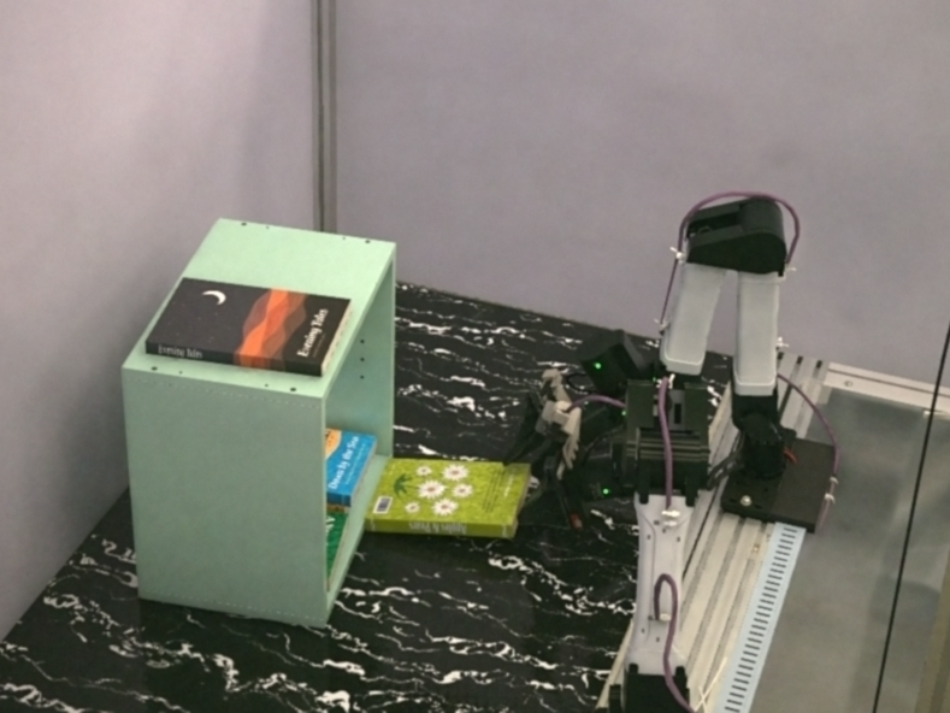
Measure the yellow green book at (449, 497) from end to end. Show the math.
True size ~ 20.3 cm
Opposite edges: (373, 494), (523, 501)
Size in pixels = sqrt((523 - 373)**2 + (501 - 494)**2) = 150 px
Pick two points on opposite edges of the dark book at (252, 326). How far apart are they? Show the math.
True size ~ 21.7 cm
Opposite edges: (160, 314), (339, 338)
Size in pixels = sqrt((339 - 160)**2 + (338 - 314)**2) = 181 px
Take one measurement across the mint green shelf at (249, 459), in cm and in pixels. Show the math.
True size ~ 48.8 cm
Opposite edges: (228, 612), (282, 227)
Size in pixels = sqrt((282 - 228)**2 + (612 - 227)**2) = 389 px
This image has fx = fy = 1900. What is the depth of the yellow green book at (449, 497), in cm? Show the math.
Distance = focal length * true size / size in pixels = 1900 * 20.3 / 150 = 257.1 cm
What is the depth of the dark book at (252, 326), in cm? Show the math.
Distance = focal length * true size / size in pixels = 1900 * 21.7 / 181 = 227.8 cm
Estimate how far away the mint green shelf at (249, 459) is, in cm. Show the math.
Distance = focal length * true size / size in pixels = 1900 * 48.8 / 389 = 238.4 cm
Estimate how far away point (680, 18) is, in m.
2.690
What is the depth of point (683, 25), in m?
2.695
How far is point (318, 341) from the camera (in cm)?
221.5
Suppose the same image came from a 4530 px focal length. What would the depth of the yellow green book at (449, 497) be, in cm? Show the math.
Distance = focal length * true size / size in pixels = 4530 * 20.3 / 150 = 613.1 cm
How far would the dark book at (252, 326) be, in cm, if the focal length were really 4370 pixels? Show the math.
Distance = focal length * true size / size in pixels = 4370 * 21.7 / 181 = 523.9 cm
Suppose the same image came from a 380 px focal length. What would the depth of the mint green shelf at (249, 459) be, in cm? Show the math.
Distance = focal length * true size / size in pixels = 380 * 48.8 / 389 = 47.7 cm
